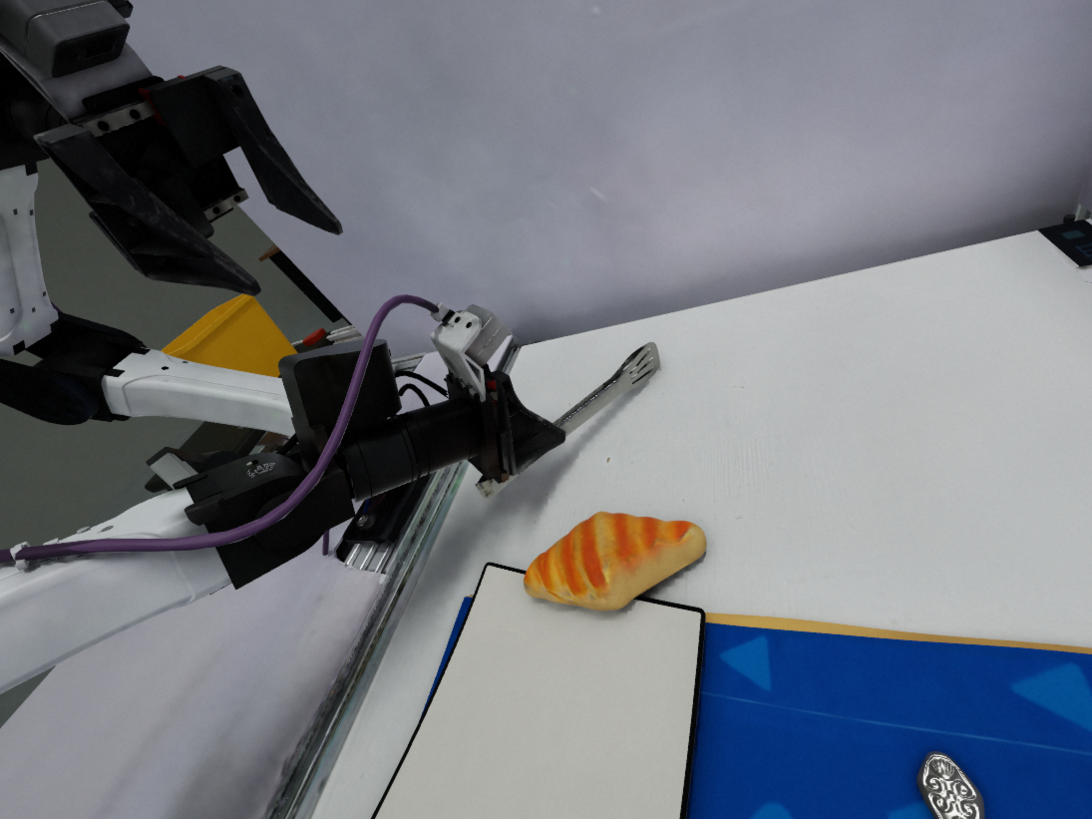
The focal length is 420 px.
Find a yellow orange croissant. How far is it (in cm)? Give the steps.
Location: (593, 580)
Endpoints: (546, 600), (670, 520)
Size in the image = √((670 − 546)² + (600 − 520)²) = 148 px
Actual size ≈ 12.3 cm
Distance from the camera = focal length × actual size / size in the image = 420 × 12.3 / 148 = 34.9 cm
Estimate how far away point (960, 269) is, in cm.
46.0
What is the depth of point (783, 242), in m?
0.567
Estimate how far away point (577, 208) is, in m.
0.599
